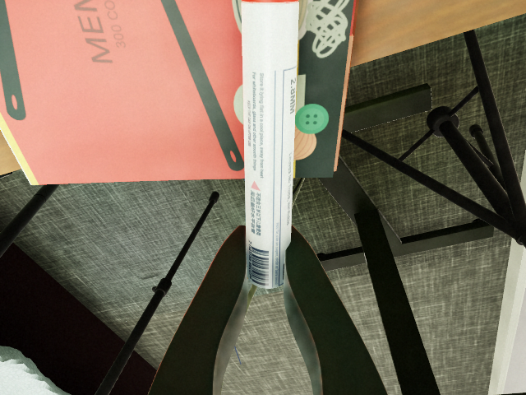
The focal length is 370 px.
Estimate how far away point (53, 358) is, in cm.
124.8
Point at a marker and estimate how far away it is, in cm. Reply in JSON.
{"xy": [267, 153], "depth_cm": 11.1}
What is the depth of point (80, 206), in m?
1.190
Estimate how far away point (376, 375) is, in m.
0.098
